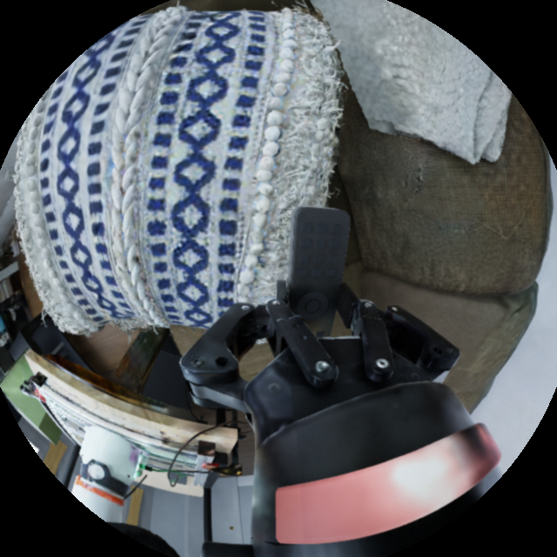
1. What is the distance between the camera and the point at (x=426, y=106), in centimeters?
The depth is 15.8 centimeters.
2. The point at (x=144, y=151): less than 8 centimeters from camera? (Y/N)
N
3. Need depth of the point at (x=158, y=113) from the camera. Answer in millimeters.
Around 120 millimeters.
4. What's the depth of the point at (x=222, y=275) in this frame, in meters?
The camera is 0.209 meters from the point at (x=222, y=275).
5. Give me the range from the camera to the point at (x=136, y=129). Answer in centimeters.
11.6 centimeters.
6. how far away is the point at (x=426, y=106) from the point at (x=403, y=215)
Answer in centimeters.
~20.9 centimeters
